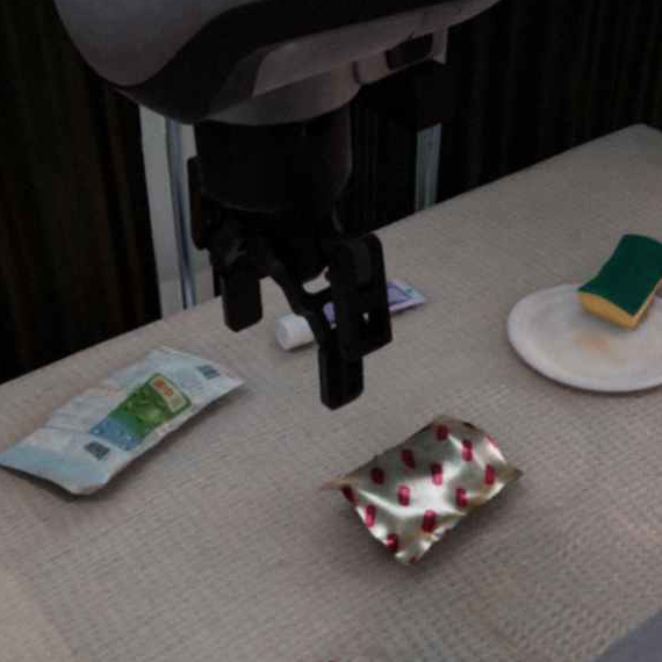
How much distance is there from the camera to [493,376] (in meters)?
1.10

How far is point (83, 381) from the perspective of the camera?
3.598 feet

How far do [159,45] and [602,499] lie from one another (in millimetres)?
699

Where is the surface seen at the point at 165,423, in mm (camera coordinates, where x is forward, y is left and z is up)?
(1010, 142, -80)

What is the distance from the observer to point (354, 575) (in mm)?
900

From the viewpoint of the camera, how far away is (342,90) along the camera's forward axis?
52.5 cm

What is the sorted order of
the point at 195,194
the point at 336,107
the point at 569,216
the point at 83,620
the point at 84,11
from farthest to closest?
1. the point at 569,216
2. the point at 83,620
3. the point at 195,194
4. the point at 336,107
5. the point at 84,11

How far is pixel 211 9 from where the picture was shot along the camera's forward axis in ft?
1.13

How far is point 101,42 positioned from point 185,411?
0.67 m

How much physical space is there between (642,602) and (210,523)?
0.34 metres

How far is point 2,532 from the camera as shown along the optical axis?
3.092 ft

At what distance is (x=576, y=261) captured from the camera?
125.3 cm

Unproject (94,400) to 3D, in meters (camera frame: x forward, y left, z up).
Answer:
(1.033, 0.208, -0.061)

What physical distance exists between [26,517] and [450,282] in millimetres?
502

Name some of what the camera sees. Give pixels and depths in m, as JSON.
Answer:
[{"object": "foil packet", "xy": [429, 502], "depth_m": 0.915}, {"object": "yellow green sponge", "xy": [633, 263], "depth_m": 1.173}, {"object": "white plate", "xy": [618, 359], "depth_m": 1.112}]

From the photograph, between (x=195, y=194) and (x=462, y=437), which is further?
(x=462, y=437)

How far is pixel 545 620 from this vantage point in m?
0.86
